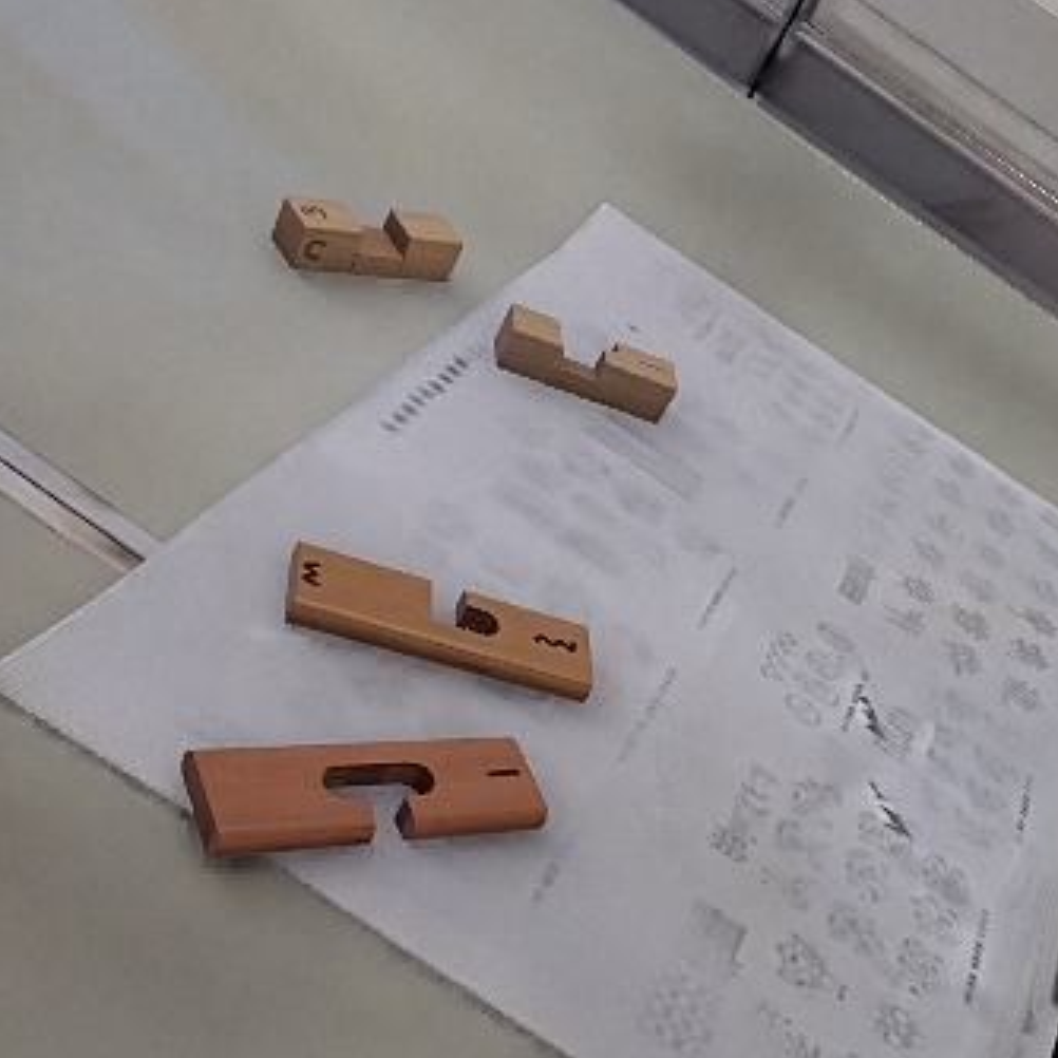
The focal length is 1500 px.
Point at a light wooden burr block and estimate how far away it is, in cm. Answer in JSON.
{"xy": [337, 229], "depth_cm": 52.5}
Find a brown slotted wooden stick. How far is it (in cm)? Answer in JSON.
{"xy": [476, 793], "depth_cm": 38.6}
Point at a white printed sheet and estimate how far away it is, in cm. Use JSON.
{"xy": [730, 574], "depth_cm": 52.7}
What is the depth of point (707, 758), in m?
0.454
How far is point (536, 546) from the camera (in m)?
0.484
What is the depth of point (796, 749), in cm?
47.8
